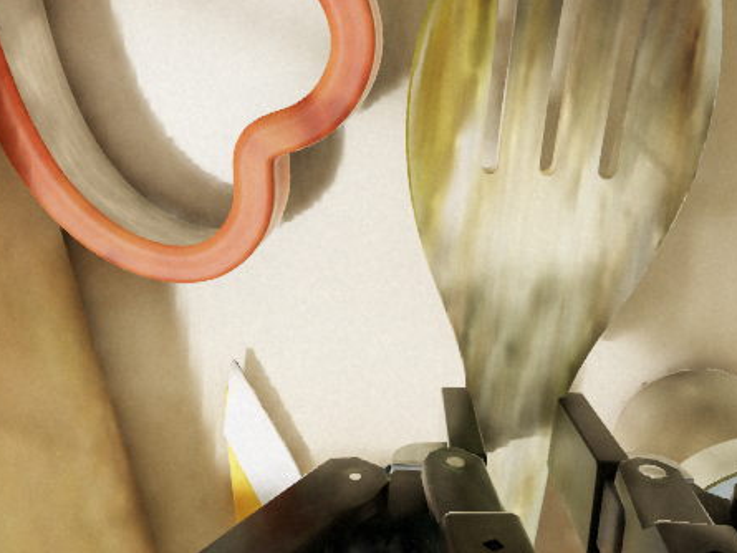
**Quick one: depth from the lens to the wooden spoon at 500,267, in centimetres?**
14.5 cm

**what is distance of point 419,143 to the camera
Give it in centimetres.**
13.4 cm

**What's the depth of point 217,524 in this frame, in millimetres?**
253 mm

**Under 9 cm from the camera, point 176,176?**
no

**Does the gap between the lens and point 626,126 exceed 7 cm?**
yes

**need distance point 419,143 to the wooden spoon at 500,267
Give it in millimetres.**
34 mm

